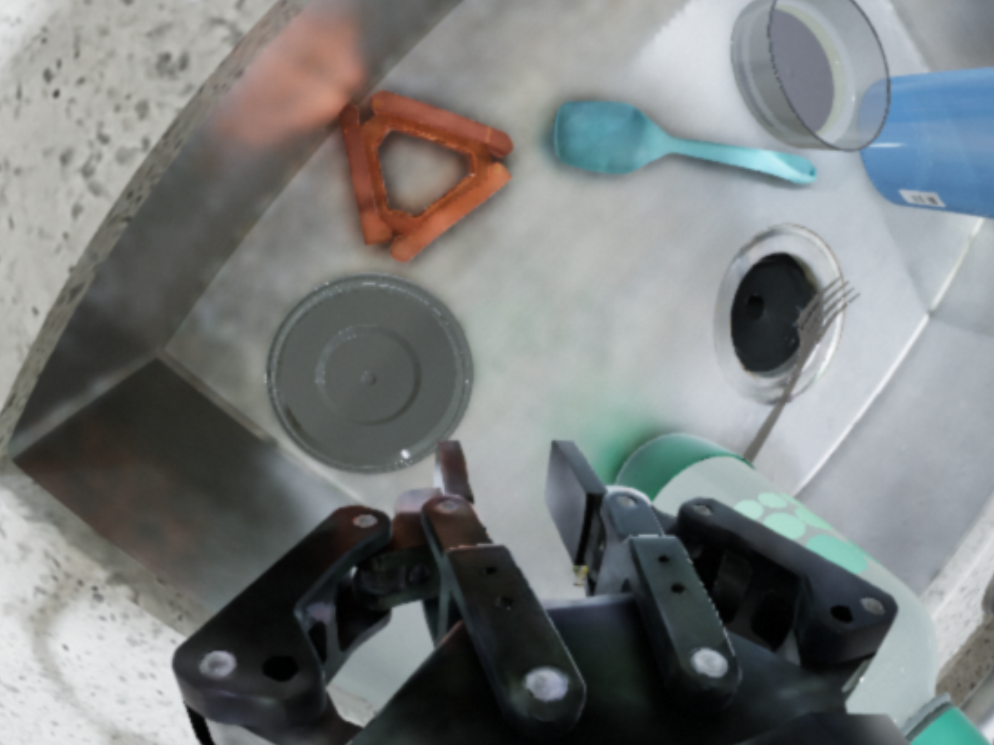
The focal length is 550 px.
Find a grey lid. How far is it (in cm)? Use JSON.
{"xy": [370, 374], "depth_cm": 28.0}
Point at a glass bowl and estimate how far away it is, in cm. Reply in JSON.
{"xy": [806, 26], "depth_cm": 22.6}
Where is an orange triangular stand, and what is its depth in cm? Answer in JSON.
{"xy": [363, 180], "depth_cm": 24.3}
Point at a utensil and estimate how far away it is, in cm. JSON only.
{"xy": [762, 435], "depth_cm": 31.3}
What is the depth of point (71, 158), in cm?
10.7
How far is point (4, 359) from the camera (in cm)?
12.0
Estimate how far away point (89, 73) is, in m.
0.100
